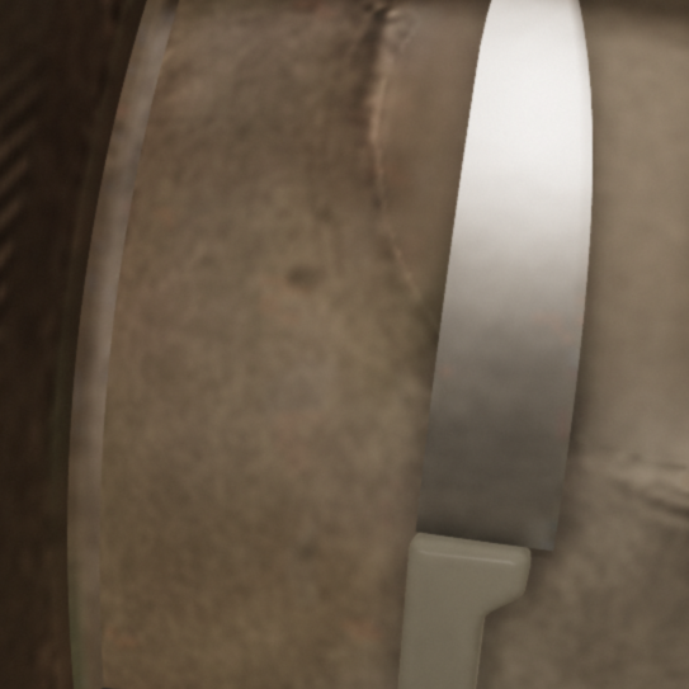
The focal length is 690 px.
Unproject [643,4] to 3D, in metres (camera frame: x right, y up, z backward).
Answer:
(0.095, 0.120, -0.203)

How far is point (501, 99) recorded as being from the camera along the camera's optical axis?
20.3cm

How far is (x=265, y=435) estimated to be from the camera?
9.01 inches

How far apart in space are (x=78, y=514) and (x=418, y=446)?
132 mm

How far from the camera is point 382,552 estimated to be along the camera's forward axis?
216 millimetres

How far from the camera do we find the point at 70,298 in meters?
0.236

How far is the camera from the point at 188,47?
24.8 cm

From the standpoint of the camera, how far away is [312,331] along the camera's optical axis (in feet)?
0.743

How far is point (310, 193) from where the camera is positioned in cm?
23.0

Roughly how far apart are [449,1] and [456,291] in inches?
4.19

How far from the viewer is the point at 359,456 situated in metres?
0.220

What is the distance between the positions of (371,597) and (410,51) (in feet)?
0.602

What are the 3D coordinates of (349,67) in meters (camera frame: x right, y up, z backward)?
(-0.001, 0.096, -0.229)

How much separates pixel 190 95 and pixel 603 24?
147 mm
